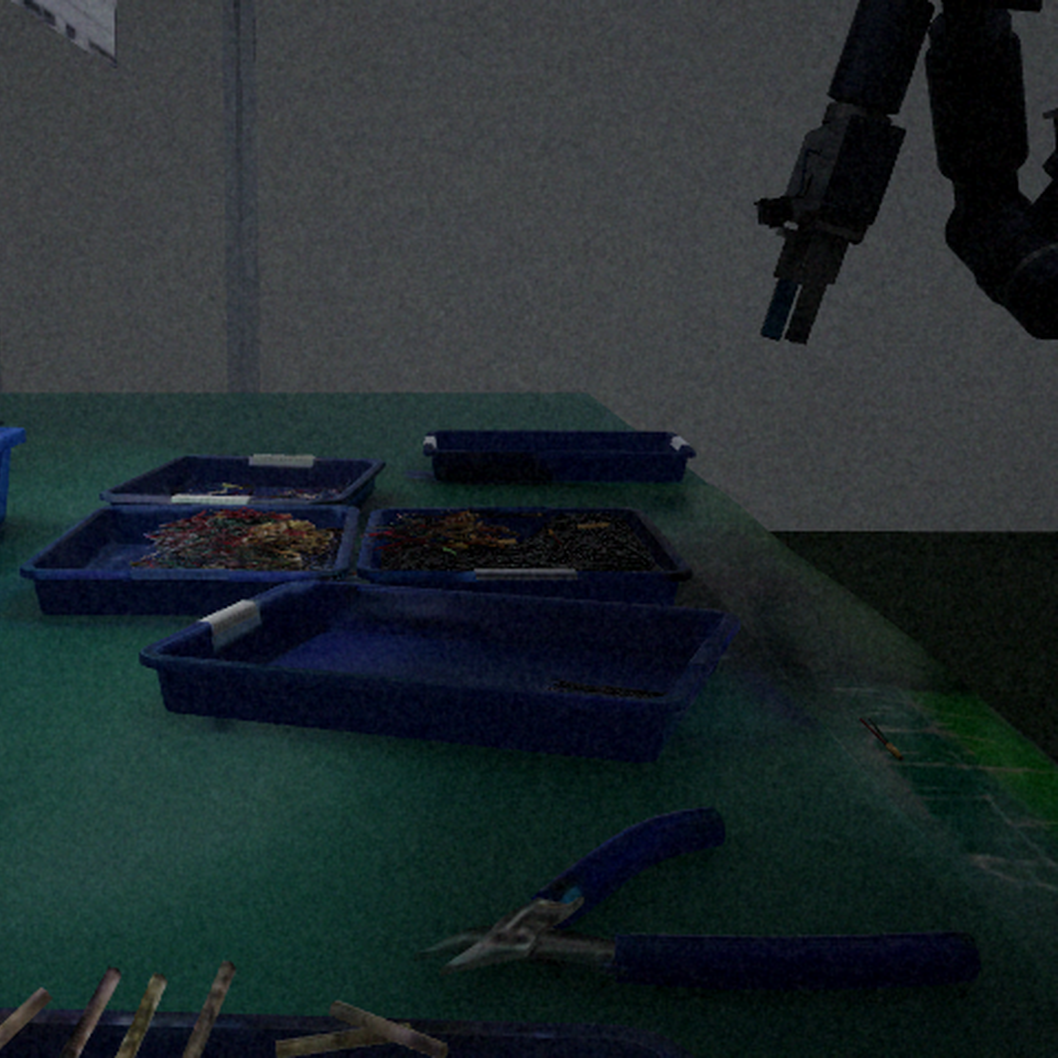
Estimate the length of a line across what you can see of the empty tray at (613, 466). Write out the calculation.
Actual size ≈ 21.6 cm
Opposite edges: (423, 456), (696, 456)
Size in pixels = 696 - 423 = 273 px
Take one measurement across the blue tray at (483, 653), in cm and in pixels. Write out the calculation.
Actual size ≈ 22.0 cm
Opposite edges: (145, 647), (702, 687)
Size in pixels = √((702 - 145)² + (687 - 647)²) = 558 px
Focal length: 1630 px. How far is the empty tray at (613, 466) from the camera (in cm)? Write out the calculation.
Distance from the camera = focal length × actual size / size in pixels = 1630 × 21.6 / 273 = 129.0 cm
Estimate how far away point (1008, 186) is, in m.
1.390
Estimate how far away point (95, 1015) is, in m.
0.332
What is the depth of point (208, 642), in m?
0.692
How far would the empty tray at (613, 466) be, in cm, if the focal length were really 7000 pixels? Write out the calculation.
Distance from the camera = focal length × actual size / size in pixels = 7000 × 21.6 / 273 = 553.8 cm
